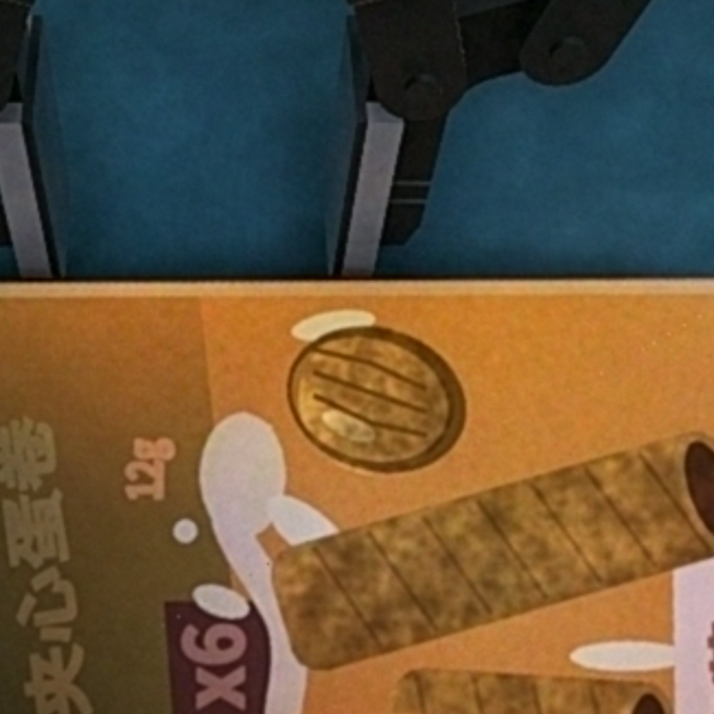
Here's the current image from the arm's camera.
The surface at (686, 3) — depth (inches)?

That's 9.2 inches.

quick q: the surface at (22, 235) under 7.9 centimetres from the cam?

no

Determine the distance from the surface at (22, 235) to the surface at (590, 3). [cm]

The distance is about 8.8 centimetres.

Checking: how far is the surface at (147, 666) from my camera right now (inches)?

Looks like 6.8 inches.

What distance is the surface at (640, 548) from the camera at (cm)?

The depth is 18.4 centimetres.

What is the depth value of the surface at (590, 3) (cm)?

That's 15.9 centimetres.

